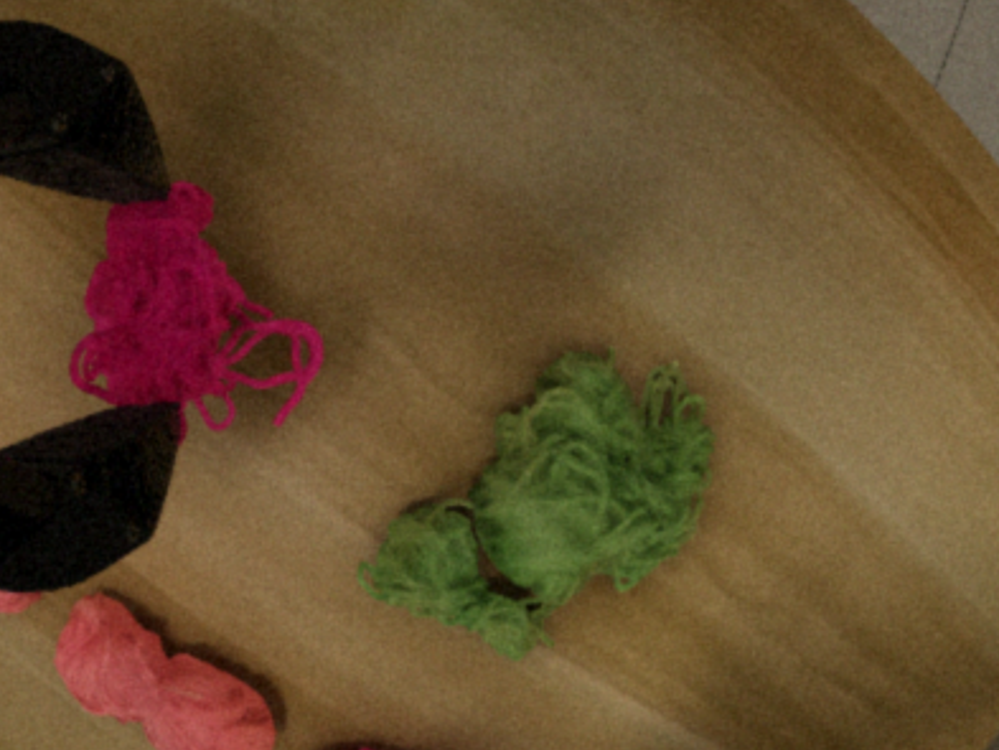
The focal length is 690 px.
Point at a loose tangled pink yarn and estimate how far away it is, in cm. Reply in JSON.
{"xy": [133, 339], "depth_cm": 18.1}
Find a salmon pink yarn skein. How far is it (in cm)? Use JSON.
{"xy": [197, 730], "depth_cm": 23.1}
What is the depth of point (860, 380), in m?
0.265
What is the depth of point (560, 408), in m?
0.233
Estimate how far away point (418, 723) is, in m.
0.272
